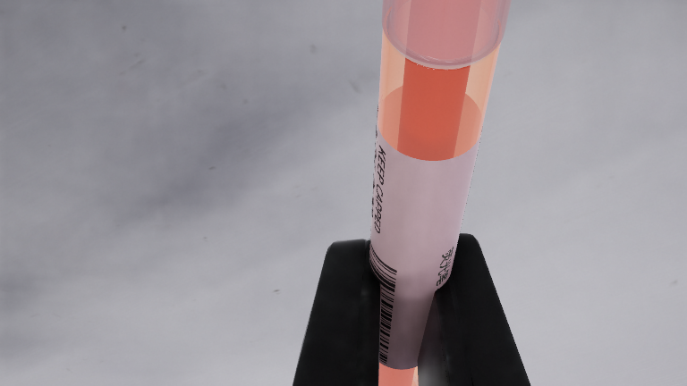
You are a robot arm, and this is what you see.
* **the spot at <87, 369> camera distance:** 39.6 cm
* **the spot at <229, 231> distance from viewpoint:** 30.9 cm
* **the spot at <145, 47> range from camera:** 24.1 cm
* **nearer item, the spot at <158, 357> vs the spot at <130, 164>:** The spot at <130, 164>
